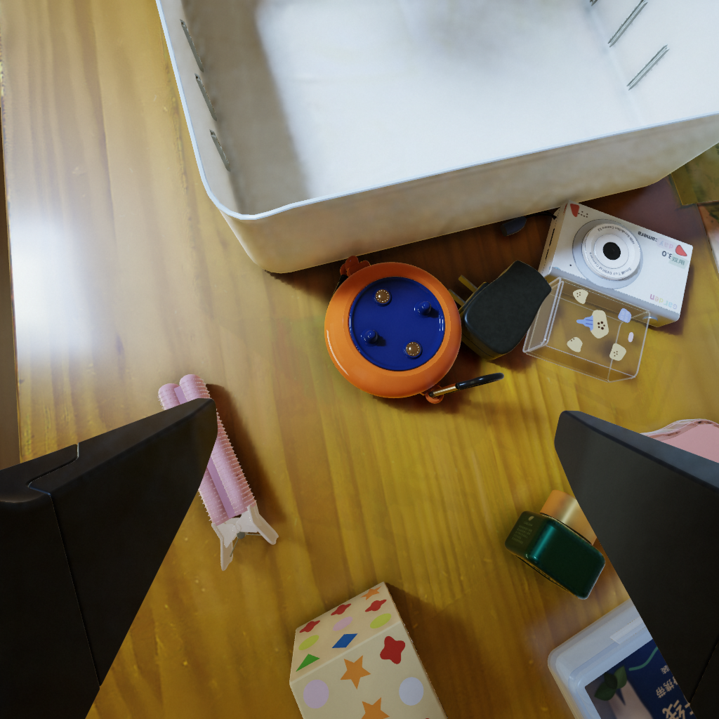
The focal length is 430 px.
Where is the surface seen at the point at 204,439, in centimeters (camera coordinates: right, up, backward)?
(-3.6, -1.8, -10.0)

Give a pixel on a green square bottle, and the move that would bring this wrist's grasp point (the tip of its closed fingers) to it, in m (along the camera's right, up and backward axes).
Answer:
(564,564), offset (0.100, -0.090, -0.115)

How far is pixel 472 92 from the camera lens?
317 mm

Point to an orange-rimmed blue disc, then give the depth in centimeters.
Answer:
(400, 336), 24.5 centimeters

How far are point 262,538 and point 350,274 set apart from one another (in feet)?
0.54

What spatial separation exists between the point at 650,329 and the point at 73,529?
341mm

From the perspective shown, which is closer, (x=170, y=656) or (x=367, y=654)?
(x=367, y=654)

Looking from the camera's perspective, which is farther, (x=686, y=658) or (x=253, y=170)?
(x=253, y=170)

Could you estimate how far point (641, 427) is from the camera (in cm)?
28.4

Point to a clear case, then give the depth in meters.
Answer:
[569, 311], 0.263 meters

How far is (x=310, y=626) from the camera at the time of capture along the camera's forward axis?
0.773ft

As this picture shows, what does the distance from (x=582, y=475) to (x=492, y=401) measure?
18.5 centimetres

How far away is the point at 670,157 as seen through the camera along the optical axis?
26.6 centimetres

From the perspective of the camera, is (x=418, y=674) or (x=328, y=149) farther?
(x=328, y=149)

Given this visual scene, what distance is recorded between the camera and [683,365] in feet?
0.97

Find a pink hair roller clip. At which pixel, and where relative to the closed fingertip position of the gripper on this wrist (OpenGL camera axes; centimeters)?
(226, 480), offset (-7.8, -4.8, -12.2)

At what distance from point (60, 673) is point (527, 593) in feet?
0.86

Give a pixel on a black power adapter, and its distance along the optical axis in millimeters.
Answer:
[486,317], 262 millimeters

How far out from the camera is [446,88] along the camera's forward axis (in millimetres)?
316

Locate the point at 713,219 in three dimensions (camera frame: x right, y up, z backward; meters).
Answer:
(0.259, 0.103, -0.317)

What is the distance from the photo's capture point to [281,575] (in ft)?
0.81

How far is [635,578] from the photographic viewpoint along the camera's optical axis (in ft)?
0.27
